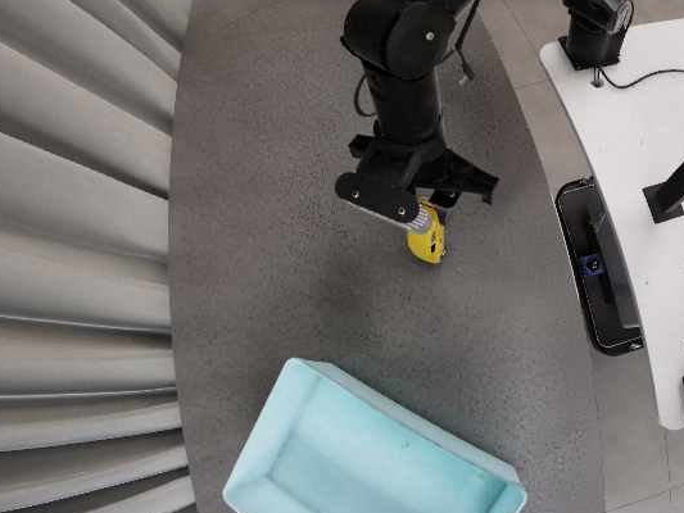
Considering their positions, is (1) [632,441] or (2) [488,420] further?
(1) [632,441]

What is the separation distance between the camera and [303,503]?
0.52 m

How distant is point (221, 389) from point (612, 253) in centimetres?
99.8

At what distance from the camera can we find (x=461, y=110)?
0.55m

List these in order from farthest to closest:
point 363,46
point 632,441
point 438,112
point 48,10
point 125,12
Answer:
point 632,441
point 125,12
point 48,10
point 438,112
point 363,46

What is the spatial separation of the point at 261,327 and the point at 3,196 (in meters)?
0.44

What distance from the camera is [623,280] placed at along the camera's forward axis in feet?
2.83

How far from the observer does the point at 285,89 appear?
0.68 metres

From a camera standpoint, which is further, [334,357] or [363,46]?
[334,357]

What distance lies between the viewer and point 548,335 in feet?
1.46

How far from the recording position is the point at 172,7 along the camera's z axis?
0.82 m

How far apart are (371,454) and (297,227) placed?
0.35m

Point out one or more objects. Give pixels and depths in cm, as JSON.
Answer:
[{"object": "light blue box", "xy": [435, 498], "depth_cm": 45.1}]

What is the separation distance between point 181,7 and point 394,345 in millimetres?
1057

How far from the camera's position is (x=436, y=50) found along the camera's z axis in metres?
0.26

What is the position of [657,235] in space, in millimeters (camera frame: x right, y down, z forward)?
(472, -32, 467)

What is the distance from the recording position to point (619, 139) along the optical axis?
0.51 meters

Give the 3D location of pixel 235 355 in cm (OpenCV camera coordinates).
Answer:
(-17.1, 15.9, 61.2)
